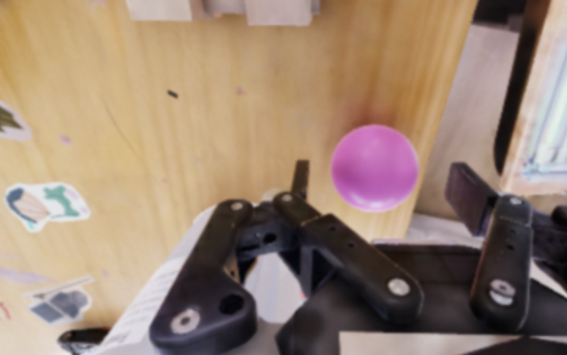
Operator: What's farther from the viewpoint: pixel 46,234 or the pink toy ball at 358,172? Reply in plain English.
Robot: Looking at pixel 46,234 and the pink toy ball at 358,172, the one further back is pixel 46,234.
Operator: Quick one: depth of pixel 132,24 in m? Reply in plain English.
Robot: Seen from the camera, pixel 132,24 lies at a depth of 0.169 meters.
Operator: Note to self: check how much farther pixel 142,95 is from the camera than pixel 203,269. Report lengths in m. Reply in plain English.
Robot: The depth of pixel 142,95 minus the depth of pixel 203,269 comes out to 0.104 meters.
Operator: Looking at this photo, what's the depth of pixel 548,297 in m? Reply in plain English.
Robot: In this image, the depth of pixel 548,297 is roughly 0.069 meters.
